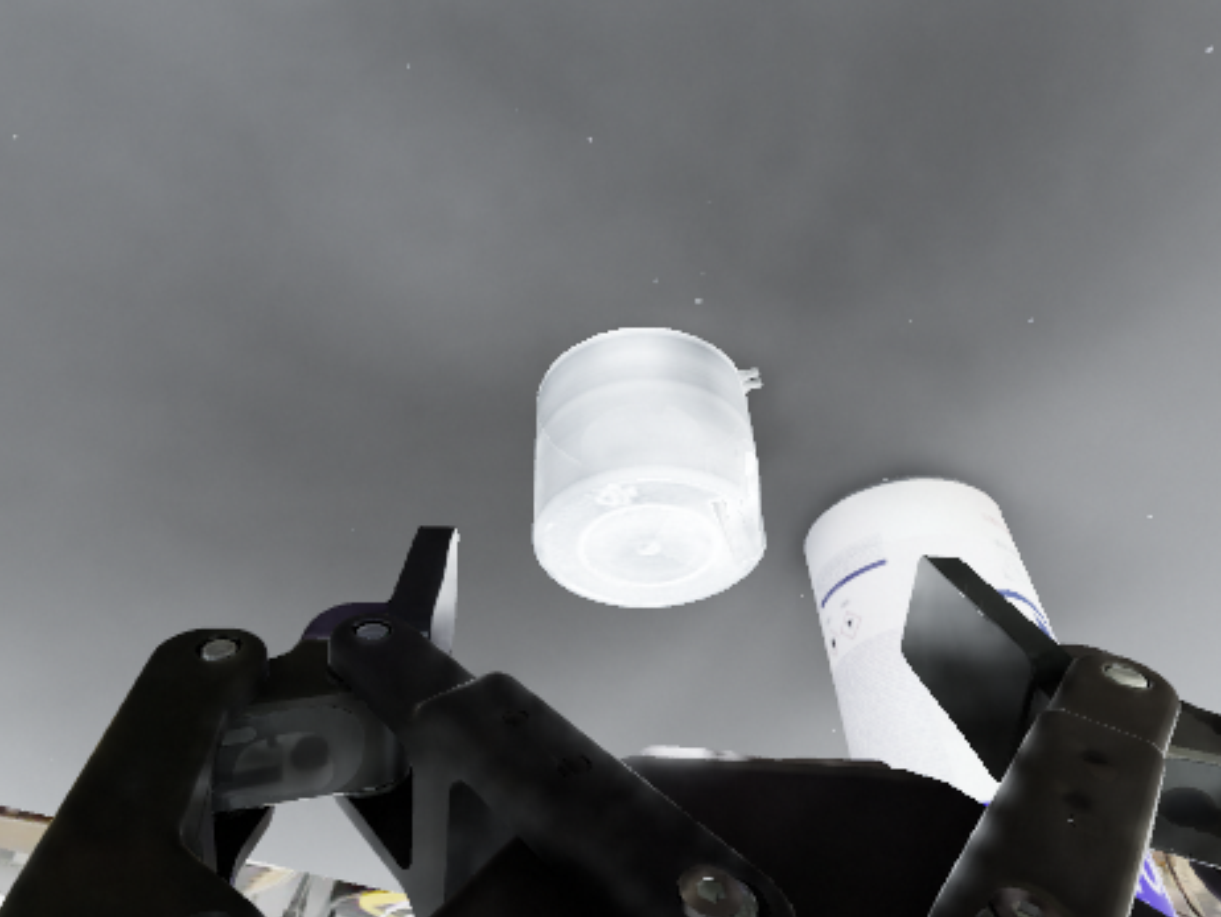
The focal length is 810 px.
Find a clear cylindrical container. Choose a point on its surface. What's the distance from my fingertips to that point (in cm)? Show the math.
Where the fingertips would meet: at (670, 555), depth ~ 16.6 cm
Clear cylindrical container: at (648, 434), depth ~ 18.9 cm
Ahead = object depth - fingertip depth = 18.9 - 16.6 = 2.3 cm
Right of the fingertips ~ 0.0 cm
Down from the fingertips ~ -2.5 cm
Distance = sqrt(ahead**2 + right**2 + down**2) = sqrt(2.3**2 + 0.0**2 + (-2.5)**2) = 3.4 cm
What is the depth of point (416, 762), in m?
0.09
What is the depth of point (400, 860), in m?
0.10
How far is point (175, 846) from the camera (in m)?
0.07
